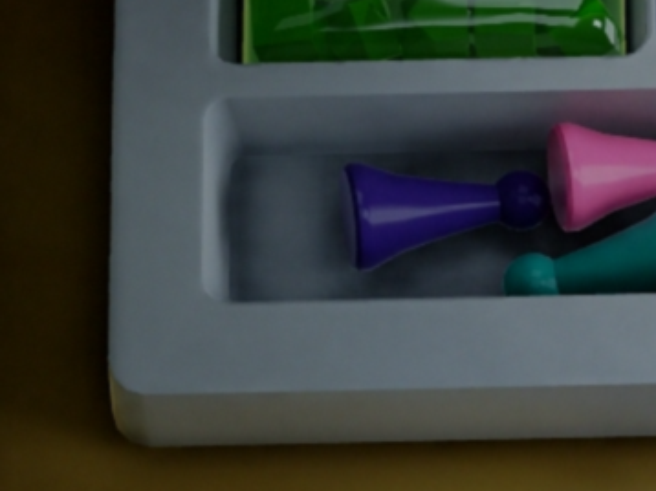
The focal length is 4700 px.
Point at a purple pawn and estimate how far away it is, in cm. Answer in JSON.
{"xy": [382, 215], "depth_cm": 58.6}
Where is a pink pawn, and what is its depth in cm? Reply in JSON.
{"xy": [625, 165], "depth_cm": 59.0}
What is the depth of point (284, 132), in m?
0.60
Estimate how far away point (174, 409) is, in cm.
57.9
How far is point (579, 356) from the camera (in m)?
0.58
